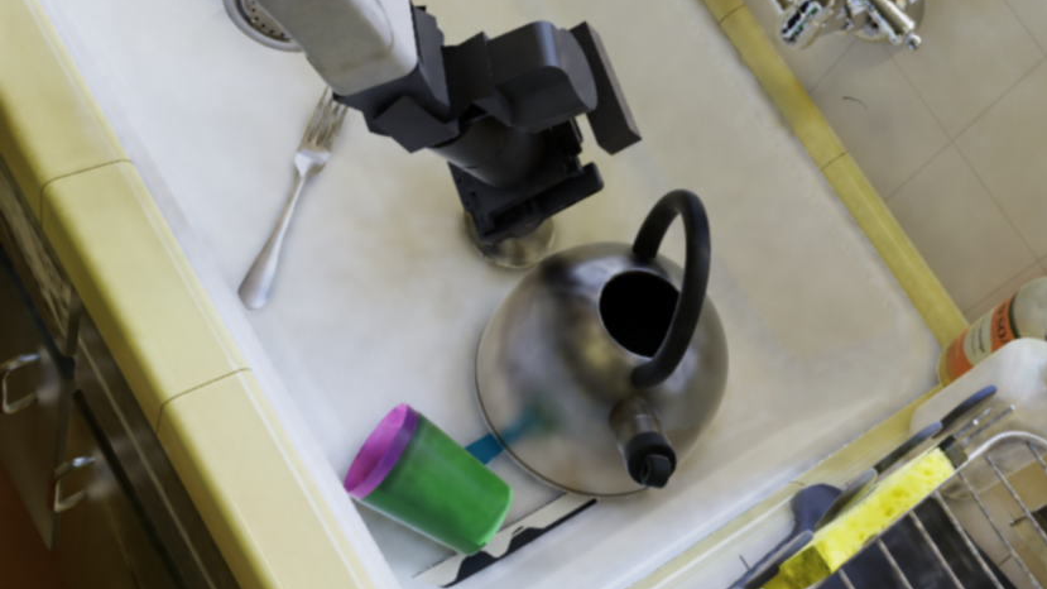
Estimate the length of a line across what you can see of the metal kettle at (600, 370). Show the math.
Physical size ≈ 19.5 cm
Opposite edges: (490, 430), (716, 309)
Size in pixels = √((716 - 490)² + (430 - 309)²) = 256 px
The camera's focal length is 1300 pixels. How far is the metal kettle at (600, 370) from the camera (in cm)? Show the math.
Distance = focal length × physical size / size in pixels = 1300 × 19.5 / 256 = 99.0 cm
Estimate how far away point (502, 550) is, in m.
0.96
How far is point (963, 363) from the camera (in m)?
0.95
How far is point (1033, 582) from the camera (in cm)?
87.0
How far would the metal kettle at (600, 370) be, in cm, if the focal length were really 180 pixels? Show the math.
Distance = focal length × physical size / size in pixels = 180 × 19.5 / 256 = 13.7 cm
